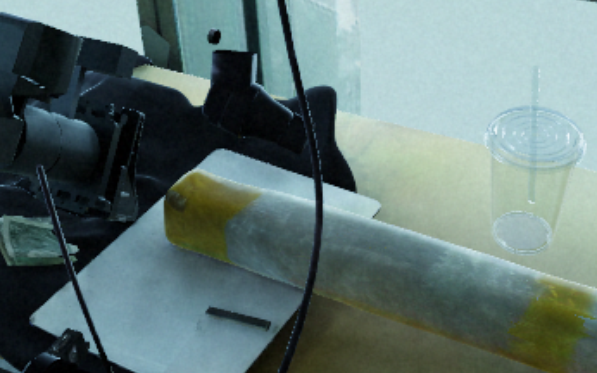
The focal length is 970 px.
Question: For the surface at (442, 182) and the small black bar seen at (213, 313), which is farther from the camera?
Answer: The surface at (442, 182)

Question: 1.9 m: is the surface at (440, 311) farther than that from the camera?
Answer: No

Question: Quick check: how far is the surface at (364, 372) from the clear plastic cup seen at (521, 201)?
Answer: 0.212 m

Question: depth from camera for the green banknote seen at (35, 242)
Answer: 0.928 m

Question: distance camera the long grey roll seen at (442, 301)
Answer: 0.780 m

